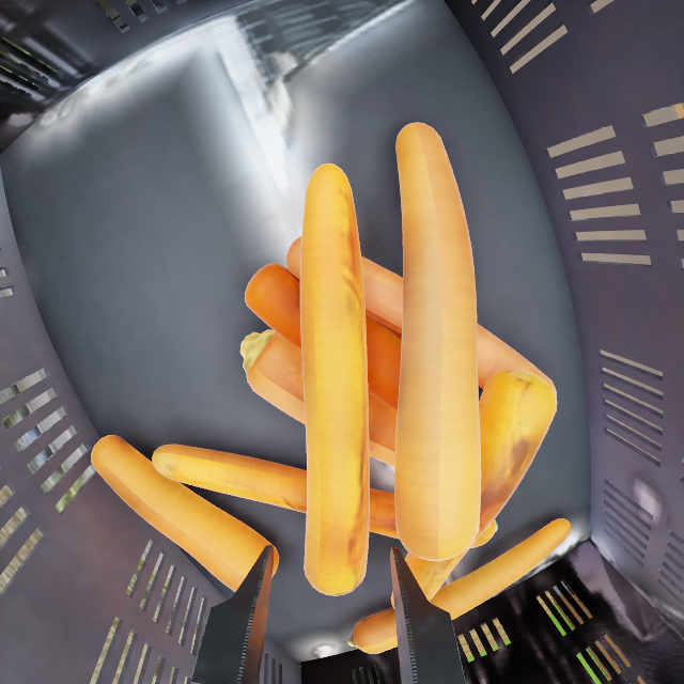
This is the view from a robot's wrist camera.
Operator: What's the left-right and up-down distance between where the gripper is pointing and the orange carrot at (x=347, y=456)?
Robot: 6mm right; 13mm up
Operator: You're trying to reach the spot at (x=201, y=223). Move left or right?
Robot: left
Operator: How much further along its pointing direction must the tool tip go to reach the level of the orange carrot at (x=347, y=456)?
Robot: 41mm
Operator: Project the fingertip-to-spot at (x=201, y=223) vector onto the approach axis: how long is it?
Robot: 109mm
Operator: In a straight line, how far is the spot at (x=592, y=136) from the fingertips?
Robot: 254mm
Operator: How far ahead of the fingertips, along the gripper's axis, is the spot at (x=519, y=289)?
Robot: 124mm
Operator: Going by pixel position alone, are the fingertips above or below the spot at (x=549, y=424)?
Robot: below
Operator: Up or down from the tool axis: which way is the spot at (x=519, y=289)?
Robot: up
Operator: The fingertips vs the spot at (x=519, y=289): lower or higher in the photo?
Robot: lower
